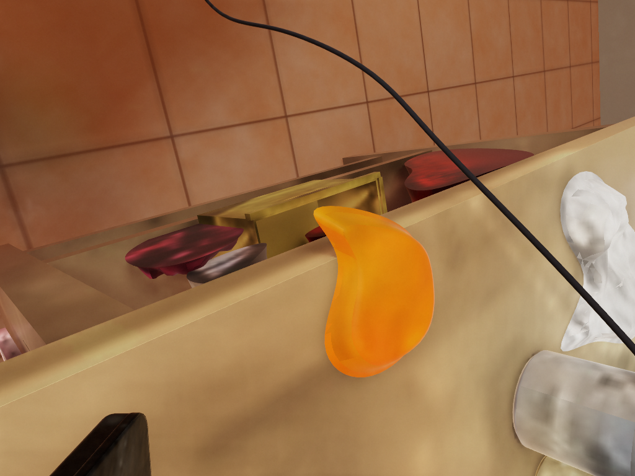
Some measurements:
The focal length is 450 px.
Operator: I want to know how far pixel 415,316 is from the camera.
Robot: approx. 9.3 in
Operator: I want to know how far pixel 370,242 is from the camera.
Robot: approx. 8.5 in
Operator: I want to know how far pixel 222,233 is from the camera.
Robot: approx. 26.1 in
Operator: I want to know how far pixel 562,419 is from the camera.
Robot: approx. 12.6 in
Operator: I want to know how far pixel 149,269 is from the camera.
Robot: approx. 22.4 in
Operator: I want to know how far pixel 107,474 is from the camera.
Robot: approx. 2.5 in
